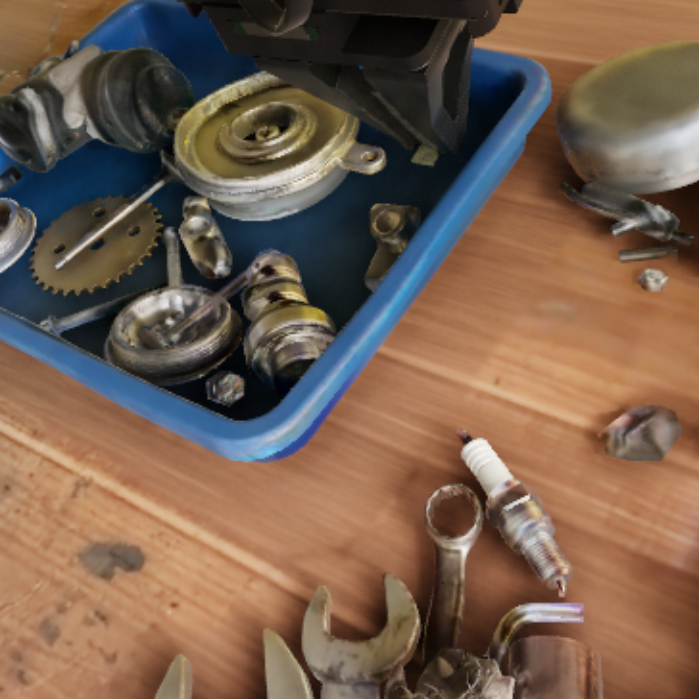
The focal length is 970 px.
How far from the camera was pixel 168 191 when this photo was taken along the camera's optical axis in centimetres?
40.8

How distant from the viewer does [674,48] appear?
34.3 centimetres

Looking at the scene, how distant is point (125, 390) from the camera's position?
299 mm

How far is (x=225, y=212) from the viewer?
1.252 feet

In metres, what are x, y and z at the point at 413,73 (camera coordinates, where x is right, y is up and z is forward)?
(0.018, 0.078, 0.268)

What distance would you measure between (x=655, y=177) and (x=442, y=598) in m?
0.157

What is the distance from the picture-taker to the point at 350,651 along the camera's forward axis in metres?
0.260

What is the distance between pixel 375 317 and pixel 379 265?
0.143 feet

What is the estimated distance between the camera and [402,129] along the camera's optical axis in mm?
335

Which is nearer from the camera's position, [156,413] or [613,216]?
[156,413]

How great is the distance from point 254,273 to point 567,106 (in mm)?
126

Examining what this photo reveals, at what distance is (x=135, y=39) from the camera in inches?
18.50

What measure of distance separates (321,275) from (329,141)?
0.052m

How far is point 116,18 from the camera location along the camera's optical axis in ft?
1.512

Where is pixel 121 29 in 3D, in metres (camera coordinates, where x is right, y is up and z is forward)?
(-0.111, 0.157, 0.464)

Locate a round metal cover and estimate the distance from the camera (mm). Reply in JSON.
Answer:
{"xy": [258, 120], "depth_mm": 392}

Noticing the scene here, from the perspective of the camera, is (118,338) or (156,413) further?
(118,338)
